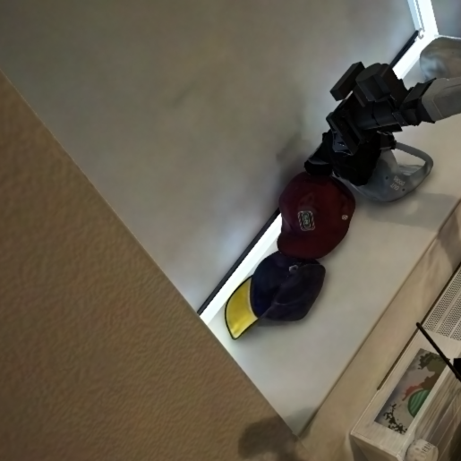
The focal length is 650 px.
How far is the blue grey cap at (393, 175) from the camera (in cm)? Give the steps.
Real span ≈ 16.0 cm
Endpoints: (371, 199), (418, 149)
Span in pixels = √((418 - 371)² + (199 - 149)²) = 69 px
Depth = focal length · real span / span in pixels = 650 · 16.0 / 69 = 150.7 cm
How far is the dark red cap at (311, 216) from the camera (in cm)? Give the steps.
Real span ≈ 17.0 cm
Endpoints: (280, 210), (349, 224)
Span in pixels = √((349 - 280)² + (224 - 210)²) = 70 px
Depth = focal length · real span / span in pixels = 650 · 17.0 / 70 = 157.9 cm
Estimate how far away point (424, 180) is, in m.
1.562
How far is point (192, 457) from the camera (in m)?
1.045
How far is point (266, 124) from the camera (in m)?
1.534
